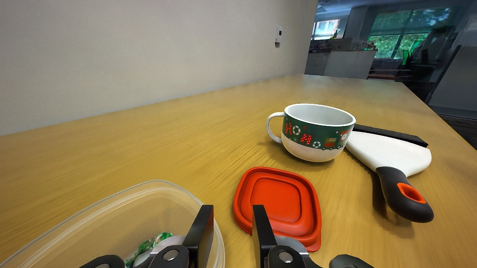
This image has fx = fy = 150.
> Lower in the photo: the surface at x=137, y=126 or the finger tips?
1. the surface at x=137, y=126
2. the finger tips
2
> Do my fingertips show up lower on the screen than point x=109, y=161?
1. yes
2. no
1
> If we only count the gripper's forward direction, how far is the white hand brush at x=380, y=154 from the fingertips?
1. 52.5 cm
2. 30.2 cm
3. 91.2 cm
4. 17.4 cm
4
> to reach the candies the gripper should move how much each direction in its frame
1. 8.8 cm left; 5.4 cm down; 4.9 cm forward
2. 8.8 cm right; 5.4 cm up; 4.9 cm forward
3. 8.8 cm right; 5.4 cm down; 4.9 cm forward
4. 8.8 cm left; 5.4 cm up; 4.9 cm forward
1
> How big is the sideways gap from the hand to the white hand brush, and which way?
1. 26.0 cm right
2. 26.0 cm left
1
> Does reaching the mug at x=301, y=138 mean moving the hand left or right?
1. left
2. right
2
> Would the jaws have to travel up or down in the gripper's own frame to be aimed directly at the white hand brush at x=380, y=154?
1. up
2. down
1
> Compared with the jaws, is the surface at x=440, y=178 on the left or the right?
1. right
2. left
1
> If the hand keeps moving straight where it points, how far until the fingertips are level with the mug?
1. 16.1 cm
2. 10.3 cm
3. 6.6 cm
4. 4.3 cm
1
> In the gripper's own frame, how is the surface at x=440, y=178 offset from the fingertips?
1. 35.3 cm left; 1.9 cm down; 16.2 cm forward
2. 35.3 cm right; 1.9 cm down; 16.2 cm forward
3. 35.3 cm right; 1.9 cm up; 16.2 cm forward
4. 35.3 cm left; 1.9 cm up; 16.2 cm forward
2
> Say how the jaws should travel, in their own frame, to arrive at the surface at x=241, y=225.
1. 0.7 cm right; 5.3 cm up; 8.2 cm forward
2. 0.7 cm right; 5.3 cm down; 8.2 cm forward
2
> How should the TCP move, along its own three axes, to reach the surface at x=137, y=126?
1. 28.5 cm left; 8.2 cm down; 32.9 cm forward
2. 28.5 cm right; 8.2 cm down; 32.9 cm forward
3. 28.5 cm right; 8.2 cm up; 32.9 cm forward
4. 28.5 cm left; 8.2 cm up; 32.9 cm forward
4
